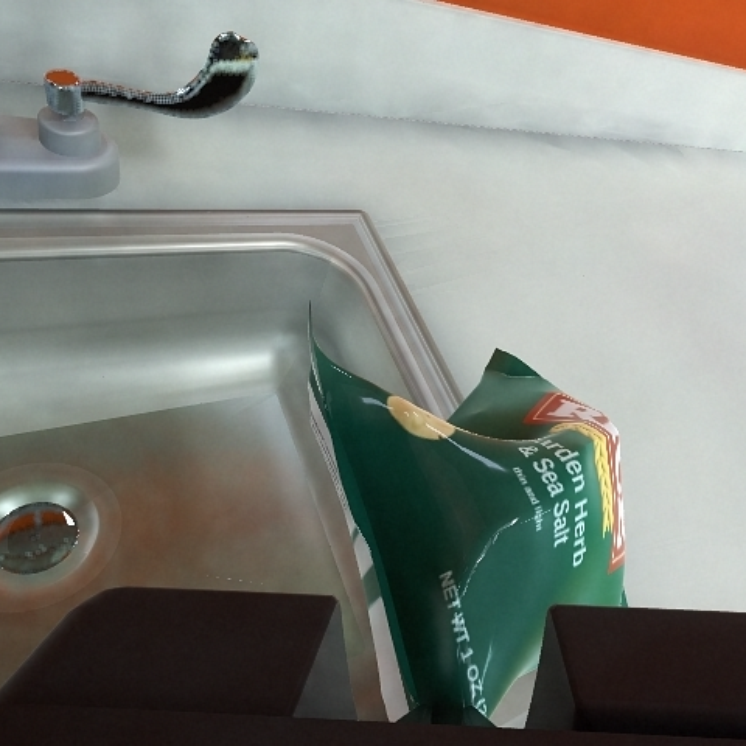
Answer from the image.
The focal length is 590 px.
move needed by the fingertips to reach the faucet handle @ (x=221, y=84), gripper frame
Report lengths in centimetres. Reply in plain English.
The gripper-frame move from the fingertips to the faucet handle is 14.3 cm to the left, 16.7 cm up and 28.0 cm forward.
